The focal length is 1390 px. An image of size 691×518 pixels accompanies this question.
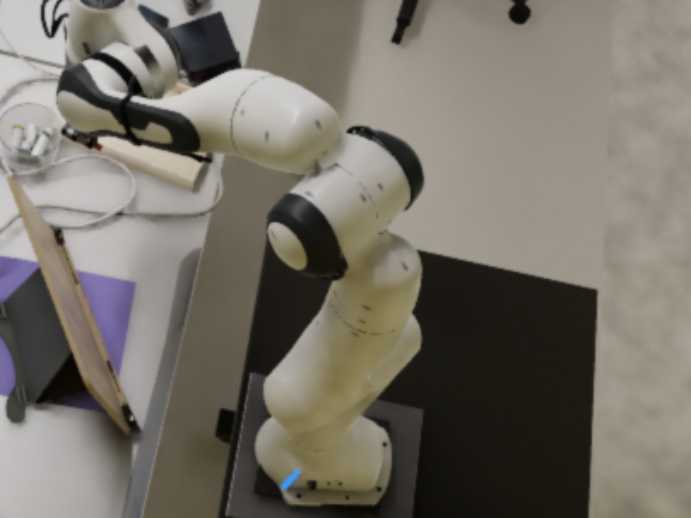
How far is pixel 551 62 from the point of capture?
3.867 m

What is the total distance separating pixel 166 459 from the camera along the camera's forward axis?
9.962 ft

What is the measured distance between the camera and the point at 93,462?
7.341 feet

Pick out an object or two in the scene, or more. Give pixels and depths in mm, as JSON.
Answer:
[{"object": "brown wooden book stand", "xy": [38, 337], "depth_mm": 2242}]

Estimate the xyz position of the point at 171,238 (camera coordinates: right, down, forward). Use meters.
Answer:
(-0.312, -0.037, 2.484)

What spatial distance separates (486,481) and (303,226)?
0.847 metres

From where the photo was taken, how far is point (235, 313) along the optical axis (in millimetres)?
3259

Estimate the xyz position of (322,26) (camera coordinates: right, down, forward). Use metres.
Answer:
(-0.064, -0.619, 3.755)

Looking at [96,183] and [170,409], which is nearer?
[96,183]

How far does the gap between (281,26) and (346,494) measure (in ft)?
5.944

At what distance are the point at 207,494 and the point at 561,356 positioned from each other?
931mm

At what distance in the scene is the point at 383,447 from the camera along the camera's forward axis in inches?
89.71

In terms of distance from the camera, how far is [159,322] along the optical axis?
94.26 inches

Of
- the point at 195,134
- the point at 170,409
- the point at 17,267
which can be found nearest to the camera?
the point at 195,134

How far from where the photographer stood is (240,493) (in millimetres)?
2203

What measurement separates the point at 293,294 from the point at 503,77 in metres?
1.569

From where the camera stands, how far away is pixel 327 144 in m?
1.685

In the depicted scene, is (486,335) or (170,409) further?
(170,409)
